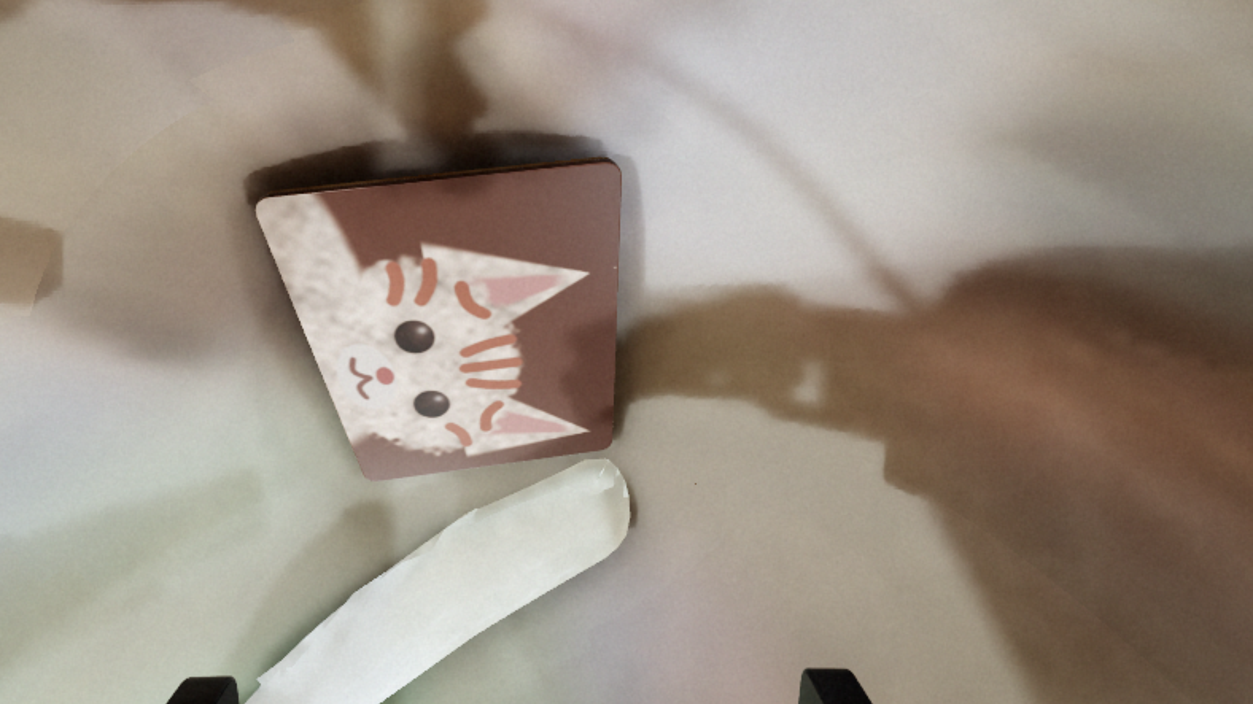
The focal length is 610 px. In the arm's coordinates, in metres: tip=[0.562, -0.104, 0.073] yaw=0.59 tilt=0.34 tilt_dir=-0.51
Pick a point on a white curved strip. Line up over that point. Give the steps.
White curved strip: at (368, 658)
Where the gripper would land: (489, 397)
Offset right in the image ~ -0.041 m
Offset up in the image ~ -0.072 m
Image right, in the arm's axes = (cos(yaw), sin(yaw)) = (cos(0.59), sin(0.59)) = (0.831, 0.556)
Image up, in the arm's axes = (-sin(yaw), cos(yaw)) = (-0.556, 0.831)
Move = offset right * image right + offset up * image up = -0.041 * (0.831, 0.556) + (-0.072) * (-0.556, 0.831) = (0.006, -0.083) m
Goal = tip + move = (0.562, -0.104) + (0.006, -0.083) = (0.568, -0.187) m
Distance to move = sqrt(0.006**2 + (-0.083)**2) = 0.083 m
Already lined up (within 0.02 m)? 0.083 >= 0.02, so no
